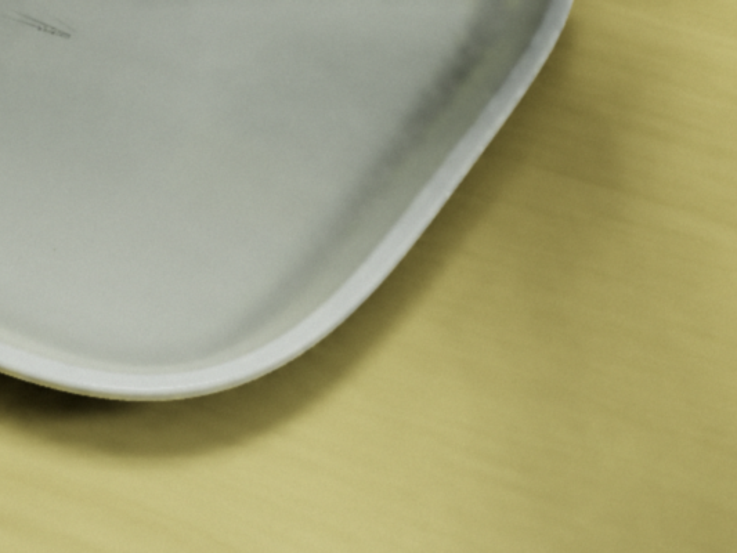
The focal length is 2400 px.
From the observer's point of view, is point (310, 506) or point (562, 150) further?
point (562, 150)

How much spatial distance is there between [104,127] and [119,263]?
0.098 feet

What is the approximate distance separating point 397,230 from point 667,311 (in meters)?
0.047

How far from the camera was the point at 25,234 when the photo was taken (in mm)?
381

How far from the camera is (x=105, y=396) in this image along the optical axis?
0.348 m

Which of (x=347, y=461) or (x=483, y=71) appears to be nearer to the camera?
(x=347, y=461)

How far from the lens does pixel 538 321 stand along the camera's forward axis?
0.379m

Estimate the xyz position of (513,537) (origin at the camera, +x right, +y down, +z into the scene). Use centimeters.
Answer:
(2.1, 3.8, 35.2)

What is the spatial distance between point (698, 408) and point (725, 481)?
0.014 m

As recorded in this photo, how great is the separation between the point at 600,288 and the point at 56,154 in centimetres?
9.2

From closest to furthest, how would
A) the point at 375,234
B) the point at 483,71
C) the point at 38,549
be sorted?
the point at 38,549 < the point at 375,234 < the point at 483,71

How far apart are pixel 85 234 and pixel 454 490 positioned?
0.242 feet

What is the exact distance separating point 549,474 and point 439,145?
0.060 m

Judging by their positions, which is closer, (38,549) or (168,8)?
(38,549)

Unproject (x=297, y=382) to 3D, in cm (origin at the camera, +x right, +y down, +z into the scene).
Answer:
(-1.1, 1.6, 36.9)

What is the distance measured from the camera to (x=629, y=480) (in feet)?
1.181

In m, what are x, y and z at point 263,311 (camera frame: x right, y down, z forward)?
(-0.016, 0.005, 0.371)

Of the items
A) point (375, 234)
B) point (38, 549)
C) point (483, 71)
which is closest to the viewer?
point (38, 549)

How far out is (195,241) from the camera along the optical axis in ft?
1.253

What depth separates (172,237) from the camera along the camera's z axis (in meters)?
0.382

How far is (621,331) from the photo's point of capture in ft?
1.244

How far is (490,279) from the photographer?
38.4cm

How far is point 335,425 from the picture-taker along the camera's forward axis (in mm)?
364
